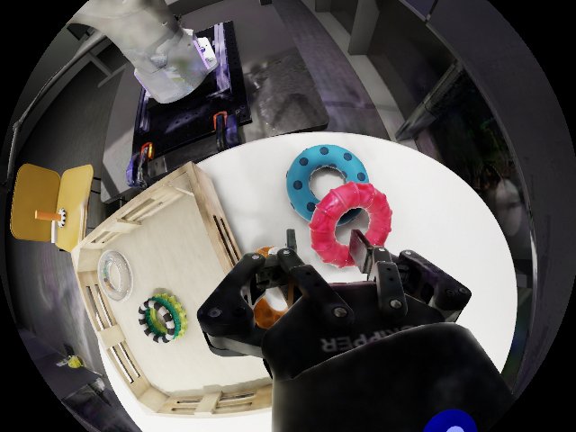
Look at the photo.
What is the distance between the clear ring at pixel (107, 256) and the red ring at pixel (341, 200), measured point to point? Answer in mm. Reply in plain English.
I'd say 333 millimeters.
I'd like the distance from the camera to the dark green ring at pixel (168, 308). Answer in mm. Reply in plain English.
Close to 205 millimeters.
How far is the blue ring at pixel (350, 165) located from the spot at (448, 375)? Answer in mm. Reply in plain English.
About 215 millimeters, straight-line.
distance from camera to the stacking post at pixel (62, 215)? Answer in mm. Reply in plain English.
Close to 578 millimeters.
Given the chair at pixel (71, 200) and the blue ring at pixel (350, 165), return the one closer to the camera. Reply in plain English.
The blue ring is nearer the lens.
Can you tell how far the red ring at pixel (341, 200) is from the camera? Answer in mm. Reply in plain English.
176 millimeters from the camera.
